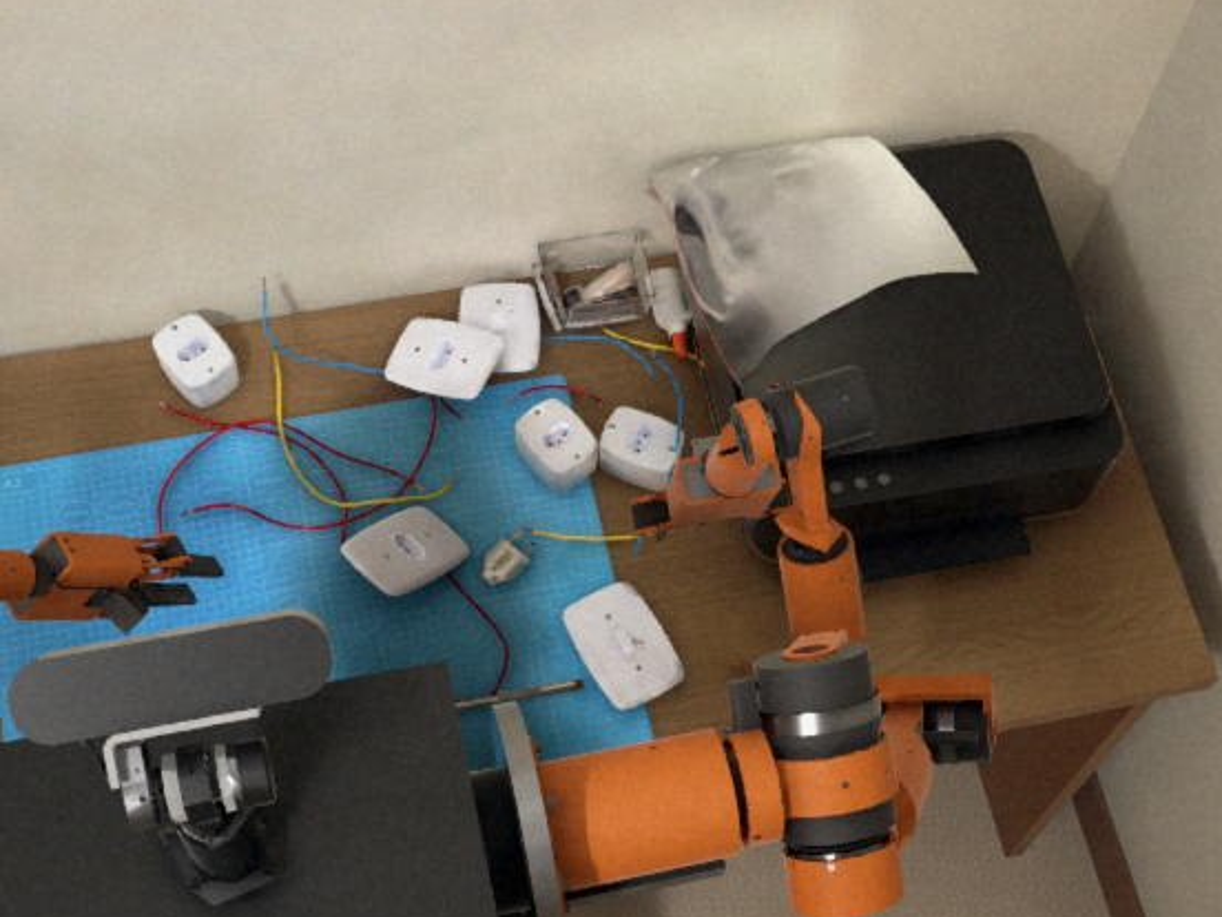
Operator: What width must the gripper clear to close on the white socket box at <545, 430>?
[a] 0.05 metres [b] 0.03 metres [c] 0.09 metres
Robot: c
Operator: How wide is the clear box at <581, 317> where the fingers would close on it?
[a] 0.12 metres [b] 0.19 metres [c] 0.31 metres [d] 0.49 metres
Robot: a
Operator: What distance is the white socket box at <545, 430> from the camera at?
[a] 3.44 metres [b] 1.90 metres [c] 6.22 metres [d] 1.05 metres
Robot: b
